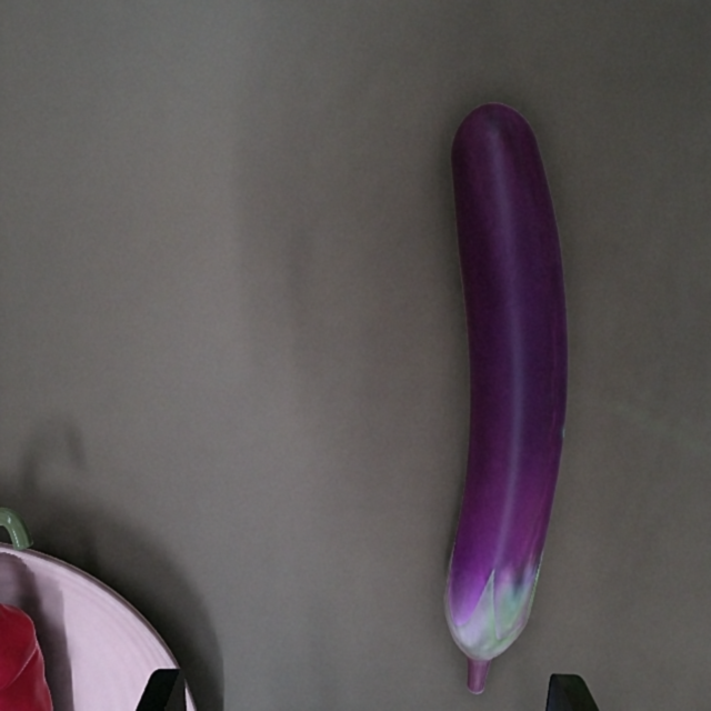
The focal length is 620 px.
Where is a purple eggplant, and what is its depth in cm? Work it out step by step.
Location: (494, 506)
Edges: (503, 651), (511, 107)
Apparent span = √((511 - 503)² + (651 - 107)²) = 544 px
Physical span ≈ 21.4 cm
Distance = focal length · physical span / apparent span = 620 · 21.4 / 544 = 24.4 cm
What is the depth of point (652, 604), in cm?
29.4
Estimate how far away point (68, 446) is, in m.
0.270
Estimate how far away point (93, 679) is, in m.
0.285
